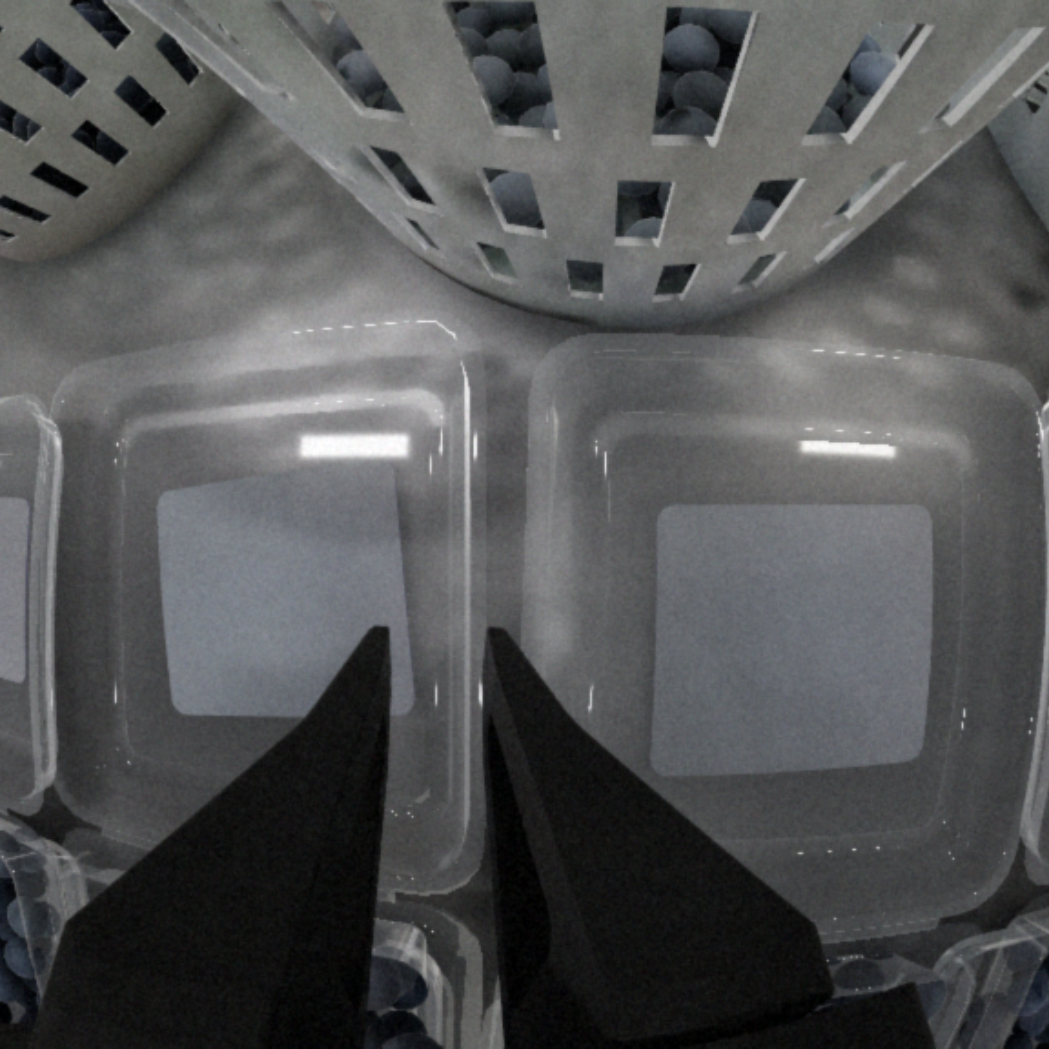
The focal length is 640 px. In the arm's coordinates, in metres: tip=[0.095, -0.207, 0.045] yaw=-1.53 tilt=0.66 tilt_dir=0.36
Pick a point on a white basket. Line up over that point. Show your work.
White basket: at (190, 117)
Going straight down, the gripper lands at: (458, 638)
Offset right in the image ≈ -0.079 m
Offset up in the image ≈ 0.140 m
Image right, in the arm's axes = (cos(yaw), sin(yaw)) = (cos(-1.53), sin(-1.53)) = (0.041, -0.999)
Image up, in the arm's axes = (-sin(yaw), cos(yaw)) = (0.999, 0.041)
Move = offset right * image right + offset up * image up = -0.079 * (0.041, -0.999) + 0.140 * (0.999, 0.041) = (0.137, 0.085) m
New position = tip + move = (0.095, -0.207) + (0.137, 0.085) = (0.232, -0.122) m
Distance to move = sqrt(0.137^2 + 0.085^2) = 0.161 m
Lined up before the move (within 0.02 m)? 0.161 >= 0.02, so no
